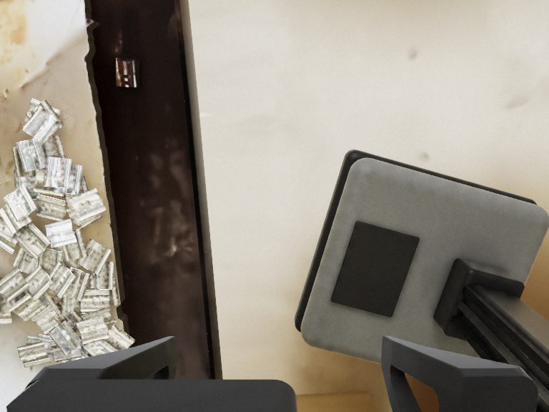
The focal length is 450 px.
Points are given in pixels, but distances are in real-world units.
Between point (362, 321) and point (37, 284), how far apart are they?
883 millimetres

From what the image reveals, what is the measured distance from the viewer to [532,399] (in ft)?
0.40

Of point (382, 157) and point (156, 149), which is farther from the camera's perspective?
point (382, 157)

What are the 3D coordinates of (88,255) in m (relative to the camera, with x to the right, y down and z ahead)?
(-0.115, 0.031, 0.280)

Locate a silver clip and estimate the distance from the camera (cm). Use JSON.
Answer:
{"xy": [46, 126], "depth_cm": 26.4}

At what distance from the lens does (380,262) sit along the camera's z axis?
1.02 meters

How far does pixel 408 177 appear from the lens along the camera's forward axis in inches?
39.35

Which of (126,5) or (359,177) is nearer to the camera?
(126,5)

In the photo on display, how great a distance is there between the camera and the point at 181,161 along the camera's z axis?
0.985 feet

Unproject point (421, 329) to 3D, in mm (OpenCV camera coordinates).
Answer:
(345, 289, 1065)

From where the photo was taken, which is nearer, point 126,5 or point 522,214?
point 126,5

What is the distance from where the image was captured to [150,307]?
1.056ft

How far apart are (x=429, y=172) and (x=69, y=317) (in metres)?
0.96

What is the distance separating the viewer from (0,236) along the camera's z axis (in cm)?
27.8

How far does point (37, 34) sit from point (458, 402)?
274 mm

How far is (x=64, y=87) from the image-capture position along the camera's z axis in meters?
0.26

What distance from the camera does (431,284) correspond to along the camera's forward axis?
1042mm

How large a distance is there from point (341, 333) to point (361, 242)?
22.9 centimetres
